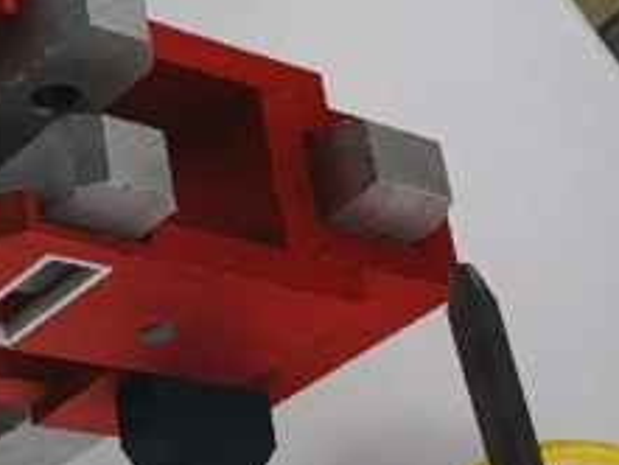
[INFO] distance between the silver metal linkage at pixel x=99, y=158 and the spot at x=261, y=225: 1.7 inches
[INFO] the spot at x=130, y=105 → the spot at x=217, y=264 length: 1.4 inches
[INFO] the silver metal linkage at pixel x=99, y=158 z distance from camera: 9.5 inches
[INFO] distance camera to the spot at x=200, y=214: 11.4 inches
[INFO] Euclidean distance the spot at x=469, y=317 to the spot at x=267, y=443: 4.4 inches
